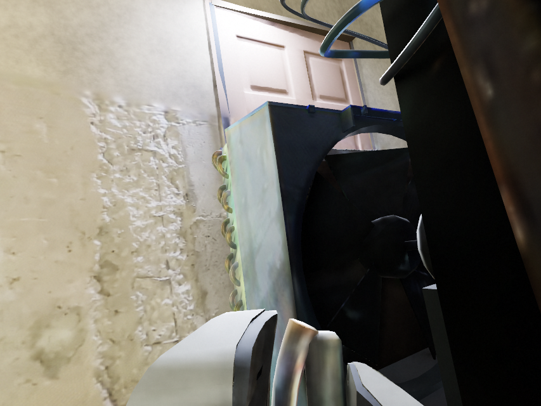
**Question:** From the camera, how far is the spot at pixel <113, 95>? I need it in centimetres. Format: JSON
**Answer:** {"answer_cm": 110.6}

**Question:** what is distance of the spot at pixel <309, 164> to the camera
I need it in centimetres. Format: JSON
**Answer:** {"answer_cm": 32.9}

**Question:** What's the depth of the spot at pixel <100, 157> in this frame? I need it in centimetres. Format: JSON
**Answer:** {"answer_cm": 104.7}

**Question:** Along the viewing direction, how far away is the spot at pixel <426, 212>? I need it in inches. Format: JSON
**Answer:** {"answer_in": 6.0}

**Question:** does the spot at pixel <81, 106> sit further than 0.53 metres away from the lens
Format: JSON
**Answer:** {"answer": true}

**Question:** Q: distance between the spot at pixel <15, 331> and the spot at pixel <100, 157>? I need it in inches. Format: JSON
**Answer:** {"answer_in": 22.3}

